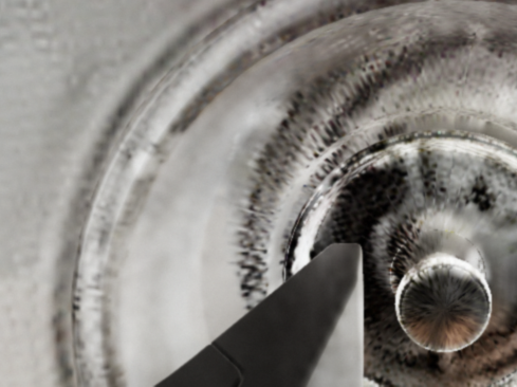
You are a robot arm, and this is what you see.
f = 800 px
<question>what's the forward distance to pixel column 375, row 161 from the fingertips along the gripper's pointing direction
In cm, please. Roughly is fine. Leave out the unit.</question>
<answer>1</answer>
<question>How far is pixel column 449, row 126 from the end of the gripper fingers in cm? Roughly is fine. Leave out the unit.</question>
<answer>2</answer>
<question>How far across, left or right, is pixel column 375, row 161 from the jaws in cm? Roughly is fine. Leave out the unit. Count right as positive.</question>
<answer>-1</answer>
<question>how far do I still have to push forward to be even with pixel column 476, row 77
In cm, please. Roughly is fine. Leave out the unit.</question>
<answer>1</answer>
